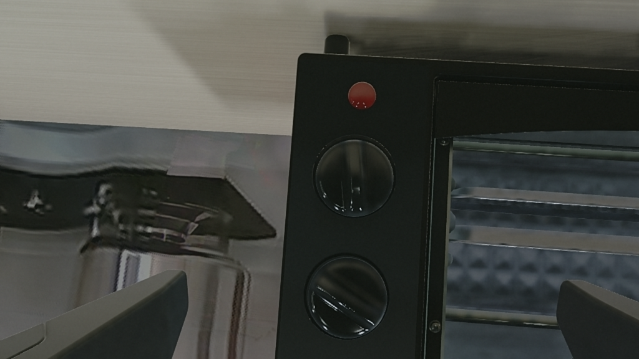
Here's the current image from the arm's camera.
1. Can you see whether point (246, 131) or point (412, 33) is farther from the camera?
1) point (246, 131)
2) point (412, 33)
1)
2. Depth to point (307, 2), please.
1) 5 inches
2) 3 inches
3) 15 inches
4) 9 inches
4)
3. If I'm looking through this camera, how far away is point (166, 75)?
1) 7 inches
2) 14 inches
2)
